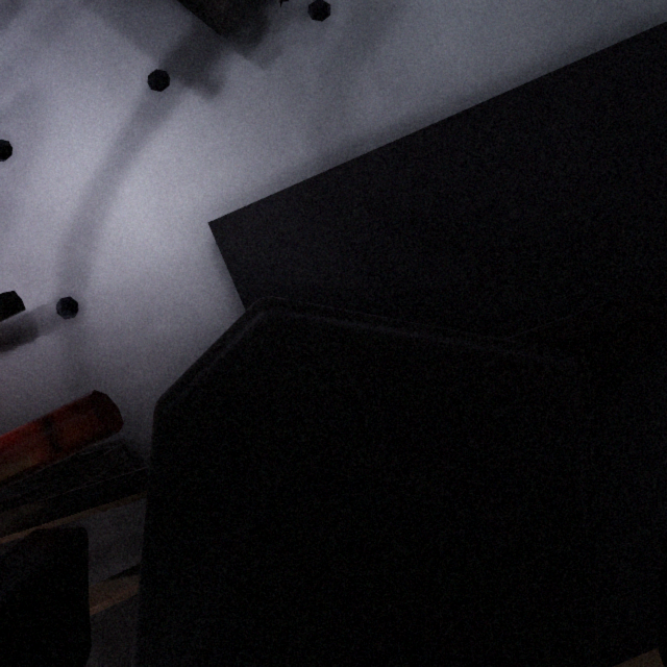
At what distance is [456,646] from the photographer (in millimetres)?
84

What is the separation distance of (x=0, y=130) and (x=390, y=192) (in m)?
0.092

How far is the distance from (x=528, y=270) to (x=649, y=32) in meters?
0.056

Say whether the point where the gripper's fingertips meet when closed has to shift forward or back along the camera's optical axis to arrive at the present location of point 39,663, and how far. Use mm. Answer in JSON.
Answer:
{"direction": "back", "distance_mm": 27}

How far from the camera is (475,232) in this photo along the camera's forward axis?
108 mm

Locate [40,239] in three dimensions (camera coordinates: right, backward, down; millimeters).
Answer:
(-68, -119, -22)

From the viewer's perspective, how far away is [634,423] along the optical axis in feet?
0.353

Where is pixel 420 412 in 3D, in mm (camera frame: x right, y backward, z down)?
(14, -84, 13)

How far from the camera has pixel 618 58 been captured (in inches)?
4.26

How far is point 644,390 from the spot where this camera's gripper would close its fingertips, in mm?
67

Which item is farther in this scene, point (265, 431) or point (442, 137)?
point (442, 137)

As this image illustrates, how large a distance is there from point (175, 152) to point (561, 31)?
91 mm

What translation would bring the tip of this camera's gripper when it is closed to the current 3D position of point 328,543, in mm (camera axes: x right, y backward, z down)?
(-6, 7, -5)

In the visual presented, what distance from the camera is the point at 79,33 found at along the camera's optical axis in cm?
12.0

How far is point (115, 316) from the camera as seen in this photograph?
0.118 meters

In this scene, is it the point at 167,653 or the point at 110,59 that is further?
the point at 110,59

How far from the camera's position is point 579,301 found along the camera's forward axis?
0.354ft

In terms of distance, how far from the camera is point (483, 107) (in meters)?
0.109

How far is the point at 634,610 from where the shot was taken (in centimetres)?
10.7

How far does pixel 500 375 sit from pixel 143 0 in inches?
4.56

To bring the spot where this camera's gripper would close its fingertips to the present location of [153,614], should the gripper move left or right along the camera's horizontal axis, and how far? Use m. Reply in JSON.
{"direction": "left", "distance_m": 0.035}

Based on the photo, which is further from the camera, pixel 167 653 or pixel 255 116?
pixel 255 116

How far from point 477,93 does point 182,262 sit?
0.077 m

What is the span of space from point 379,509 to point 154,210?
0.082 metres

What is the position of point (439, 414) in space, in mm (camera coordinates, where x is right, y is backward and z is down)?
(17, -84, 13)
